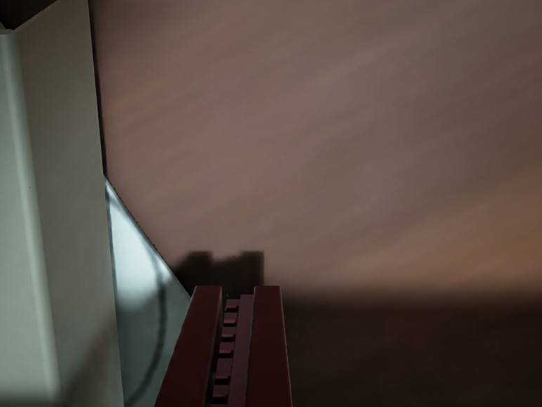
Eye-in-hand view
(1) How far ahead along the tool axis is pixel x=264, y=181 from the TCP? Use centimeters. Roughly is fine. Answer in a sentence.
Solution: The forward distance from the fingertips along the tool axis to pixel x=264, y=181 is 2 centimeters.
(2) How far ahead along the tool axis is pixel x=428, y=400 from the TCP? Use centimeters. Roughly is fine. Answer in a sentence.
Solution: The forward distance from the fingertips along the tool axis to pixel x=428, y=400 is 2 centimeters.
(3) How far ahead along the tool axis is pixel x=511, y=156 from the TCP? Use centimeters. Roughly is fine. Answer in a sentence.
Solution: The forward distance from the fingertips along the tool axis to pixel x=511, y=156 is 2 centimeters.
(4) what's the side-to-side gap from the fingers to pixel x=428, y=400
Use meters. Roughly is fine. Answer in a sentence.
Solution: Lining my fingers up with pixel x=428, y=400 takes a sideways move of 0.03 meters to the right.
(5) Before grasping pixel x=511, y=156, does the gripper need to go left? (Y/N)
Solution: N.
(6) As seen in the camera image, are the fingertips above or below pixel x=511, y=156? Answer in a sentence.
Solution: The fingertips appear below pixel x=511, y=156 in the camera image.
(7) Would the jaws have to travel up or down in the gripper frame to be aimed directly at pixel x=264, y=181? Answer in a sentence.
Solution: In the tool frame, the vertical direction toward pixel x=264, y=181 is up.
